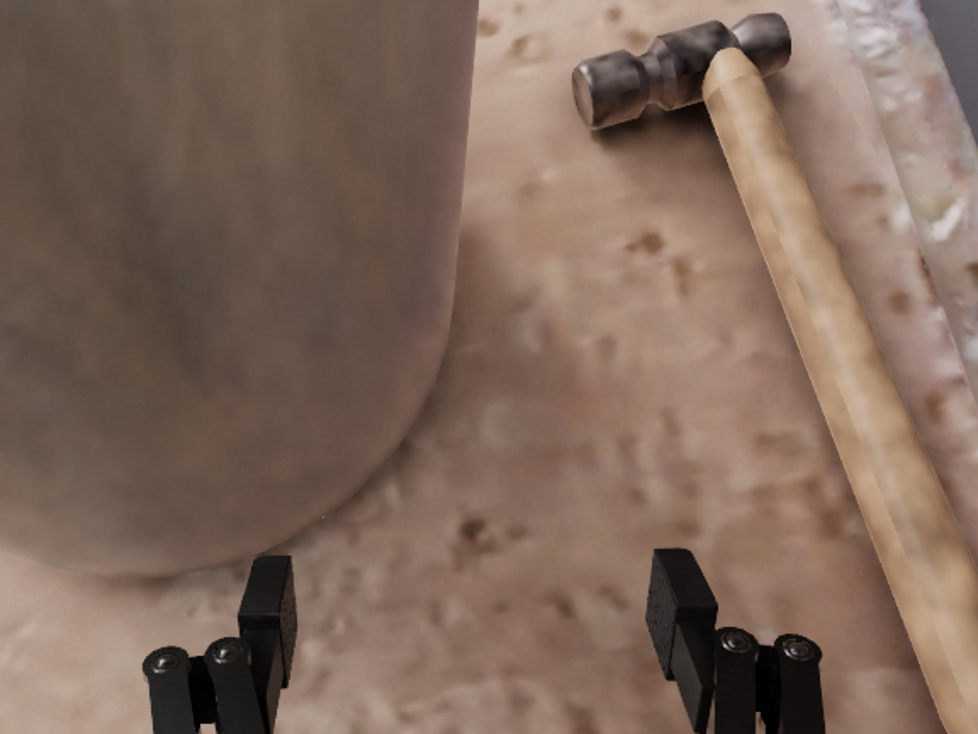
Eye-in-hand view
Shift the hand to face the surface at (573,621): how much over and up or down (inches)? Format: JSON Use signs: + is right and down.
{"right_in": 1.7, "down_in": 4.0}
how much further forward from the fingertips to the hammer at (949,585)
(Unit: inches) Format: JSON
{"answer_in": 3.4}
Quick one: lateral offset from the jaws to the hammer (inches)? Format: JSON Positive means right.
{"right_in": 6.4}
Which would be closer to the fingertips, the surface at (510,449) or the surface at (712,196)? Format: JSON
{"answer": "surface at (510,449)"}
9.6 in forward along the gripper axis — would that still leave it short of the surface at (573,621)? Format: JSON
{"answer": false}
